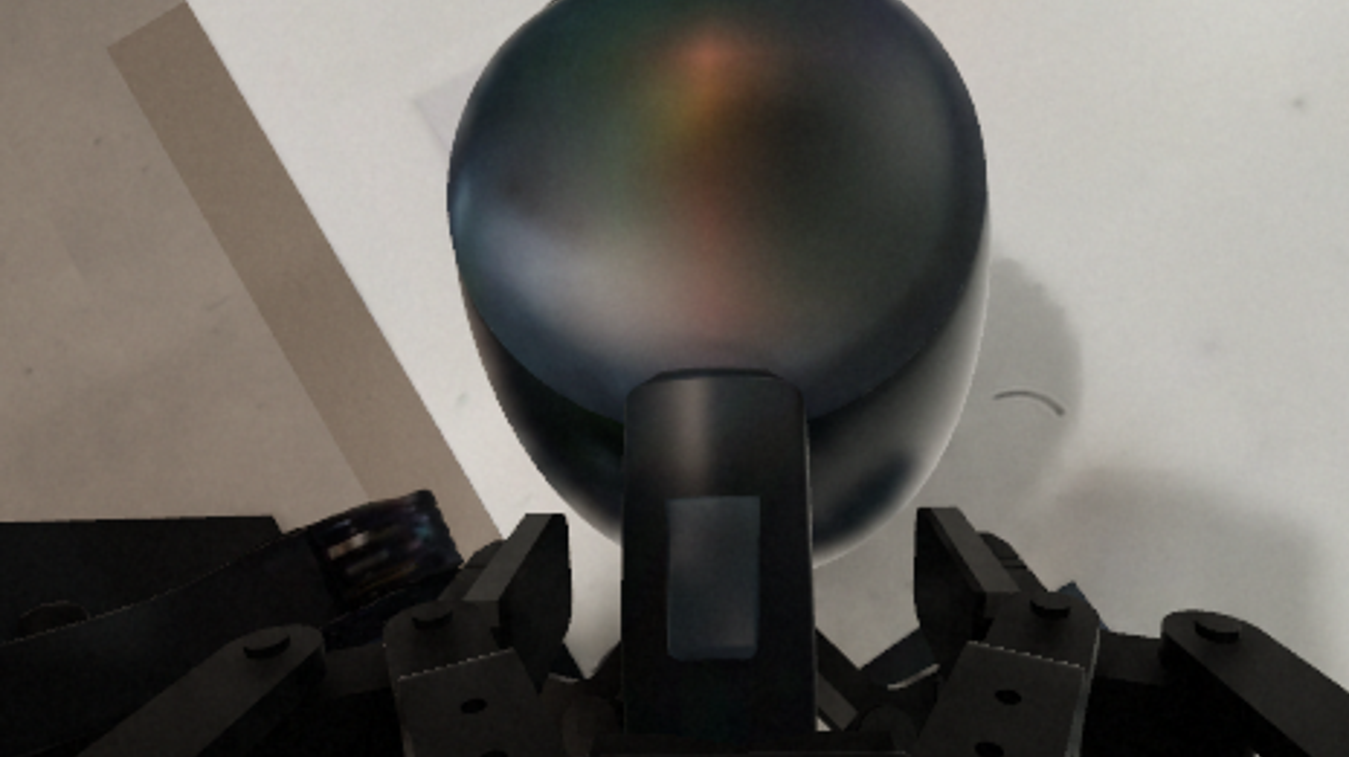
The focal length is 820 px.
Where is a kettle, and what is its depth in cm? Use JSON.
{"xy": [648, 175], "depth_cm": 15.9}
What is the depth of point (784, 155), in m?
0.159
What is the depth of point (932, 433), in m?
0.208
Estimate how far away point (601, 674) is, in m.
0.183
